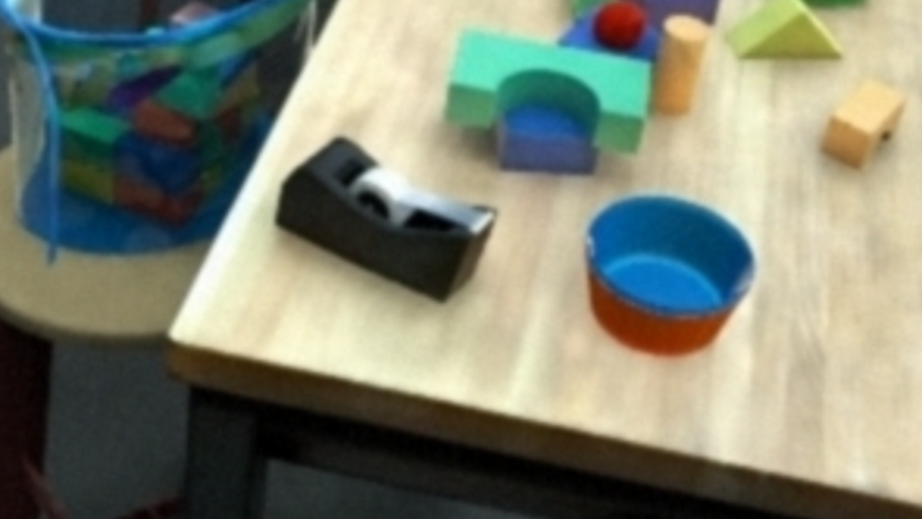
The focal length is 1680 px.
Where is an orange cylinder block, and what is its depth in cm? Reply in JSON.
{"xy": [682, 54], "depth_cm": 137.1}
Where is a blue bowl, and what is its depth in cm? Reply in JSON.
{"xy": [661, 257], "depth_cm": 123.0}
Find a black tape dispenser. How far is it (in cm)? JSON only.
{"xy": [310, 198], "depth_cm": 117.9}
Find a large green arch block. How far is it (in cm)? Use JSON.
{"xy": [611, 101], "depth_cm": 127.6}
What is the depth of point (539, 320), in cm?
117.2
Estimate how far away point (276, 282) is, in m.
1.160
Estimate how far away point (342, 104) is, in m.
1.344
